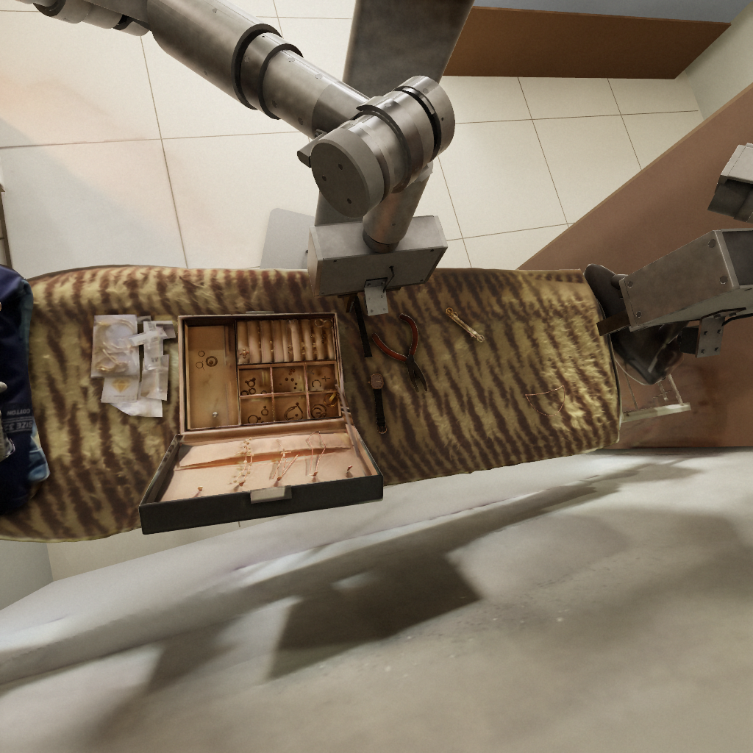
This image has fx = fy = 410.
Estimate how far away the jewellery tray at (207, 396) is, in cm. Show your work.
Physical size ≈ 19.6 cm
Opposite edges: (184, 375), (338, 371)
Apparent size = √((338 - 184)² + (375 - 371)²) = 154 px
Distance from the camera = focal length · physical size / apparent size = 410 · 19.6 / 154 = 52.2 cm
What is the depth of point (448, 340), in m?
0.641
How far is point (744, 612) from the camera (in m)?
0.293
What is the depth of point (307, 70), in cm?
29.5
